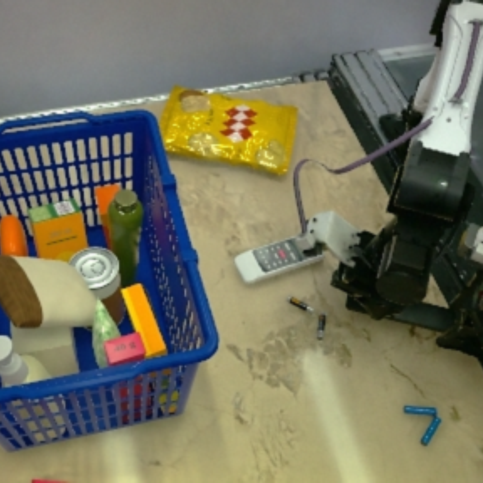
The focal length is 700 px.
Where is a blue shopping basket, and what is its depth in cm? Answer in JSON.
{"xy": [156, 180], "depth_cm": 92.5}
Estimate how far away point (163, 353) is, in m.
0.78
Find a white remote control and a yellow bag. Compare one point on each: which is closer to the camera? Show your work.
White remote control: at (267, 260), depth ≈ 105.1 cm
Yellow bag: at (260, 148), depth ≈ 118.2 cm
Depths: 105.1 < 118.2
Answer: white remote control
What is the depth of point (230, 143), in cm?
117.9
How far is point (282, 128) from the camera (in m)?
1.22
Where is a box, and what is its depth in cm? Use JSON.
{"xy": [135, 292], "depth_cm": 83.5}
